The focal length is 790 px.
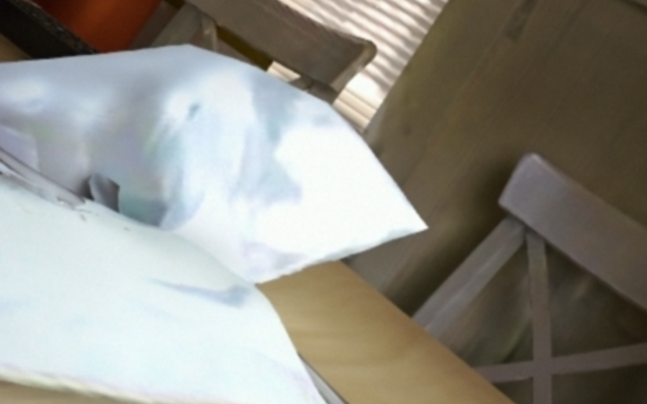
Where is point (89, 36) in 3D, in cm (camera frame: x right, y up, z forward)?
(-43.8, 31.0, 146.9)

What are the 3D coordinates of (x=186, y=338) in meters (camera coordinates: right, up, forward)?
(-0.046, -0.046, 0.264)

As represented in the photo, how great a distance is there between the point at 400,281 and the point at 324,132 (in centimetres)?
95.0

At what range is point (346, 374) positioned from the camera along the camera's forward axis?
0.373 metres

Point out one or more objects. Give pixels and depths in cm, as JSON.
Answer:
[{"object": "flat napkin", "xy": [81, 278], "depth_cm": 26.1}, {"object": "wooden chair", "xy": [308, 39], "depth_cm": 130.0}]

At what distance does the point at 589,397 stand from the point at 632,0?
1.982ft

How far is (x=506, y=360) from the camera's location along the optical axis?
123.3cm

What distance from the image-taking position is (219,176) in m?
0.387

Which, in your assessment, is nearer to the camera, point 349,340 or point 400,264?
point 349,340

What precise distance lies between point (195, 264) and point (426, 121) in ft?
3.437

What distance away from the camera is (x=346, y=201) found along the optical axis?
39.3cm

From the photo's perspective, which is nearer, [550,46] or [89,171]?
[89,171]

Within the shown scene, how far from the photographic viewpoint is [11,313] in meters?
0.223

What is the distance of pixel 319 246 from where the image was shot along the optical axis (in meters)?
0.374

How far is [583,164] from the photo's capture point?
1.222 metres

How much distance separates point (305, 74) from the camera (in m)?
1.264

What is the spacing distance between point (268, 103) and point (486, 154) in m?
0.930

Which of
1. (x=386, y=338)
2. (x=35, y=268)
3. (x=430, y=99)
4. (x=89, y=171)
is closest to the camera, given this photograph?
(x=35, y=268)
